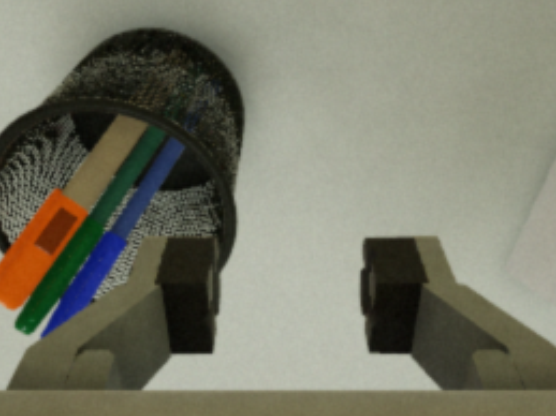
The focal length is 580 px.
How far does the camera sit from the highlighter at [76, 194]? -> 22.2 centimetres
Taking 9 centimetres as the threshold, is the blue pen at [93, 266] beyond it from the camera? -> yep
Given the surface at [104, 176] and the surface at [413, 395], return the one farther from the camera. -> the surface at [104, 176]
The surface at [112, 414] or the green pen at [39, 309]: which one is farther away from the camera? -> the green pen at [39, 309]
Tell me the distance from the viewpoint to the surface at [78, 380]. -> 8.3 centimetres
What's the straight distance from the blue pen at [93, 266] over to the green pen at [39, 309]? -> 2.5 centimetres
